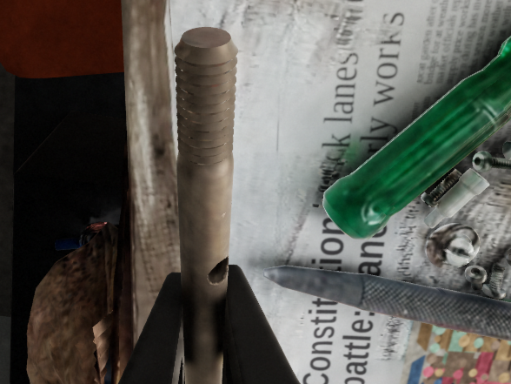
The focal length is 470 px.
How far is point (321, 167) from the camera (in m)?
0.157
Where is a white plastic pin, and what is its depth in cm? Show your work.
Location: (467, 190)
Edge pixels: (429, 226), (480, 175)
Size in pixels = √((480 − 429)² + (226 − 175)²) = 72 px
Physical size ≈ 2.3 cm
Depth = focal length × physical size / size in pixels = 470 × 2.3 / 72 = 15.0 cm
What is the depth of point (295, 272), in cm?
16.2
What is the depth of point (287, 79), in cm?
14.6
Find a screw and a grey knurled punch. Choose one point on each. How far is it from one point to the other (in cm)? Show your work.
Screw: pixel (430, 198), depth ≈ 15.4 cm
Grey knurled punch: pixel (434, 313), depth ≈ 16.1 cm
Difference across the image ≈ 4.0 cm
Depth difference = 16.1 − 15.4 = 0.7 cm
Distance = √(difference across the image² + depth difference²) = √(4.0² + 0.7²) = 4.1 cm
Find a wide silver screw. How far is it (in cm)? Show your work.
Location: (461, 241)
Edge pixels: (424, 245), (479, 245)
Size in pixels = 479 − 424 = 55 px
Physical size ≈ 1.9 cm
Depth = focal length × physical size / size in pixels = 470 × 1.9 / 55 = 16.2 cm
